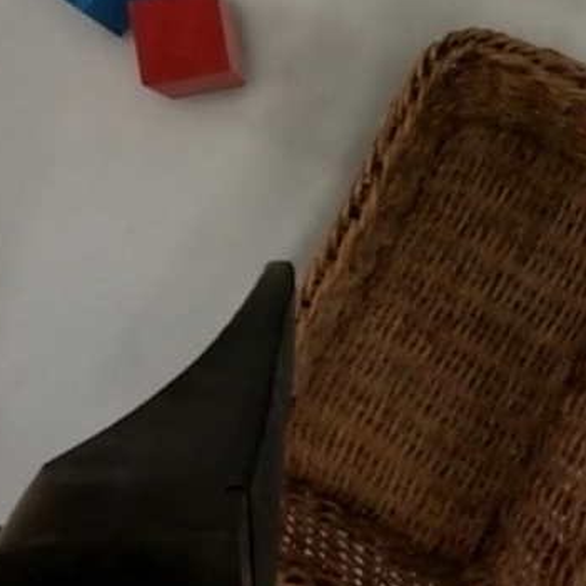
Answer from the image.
Q1. Calculate the distance from the red cube near 187,45 to the spot at pixel 433,216.
A1. 0.167 m

Q2. How much distance separates the camera from the brown wicker basket near 506,74?
A2. 0.235 m

Q3. In this picture, how far from the camera is the red cube near 187,45?
A3. 0.254 m

Q4. camera to the spot at pixel 433,216 distance pls
A4. 0.289 m

Q5. Which of the spot at pixel 540,157 or the spot at pixel 104,291 is the shorter distance from the camera?
A5. The spot at pixel 540,157

Q6. Is it more than 0.9 m from the camera to the spot at pixel 136,371?
A6. No

Q7. What's the depth of the spot at pixel 266,107 in this frame?
A7. 0.304 m

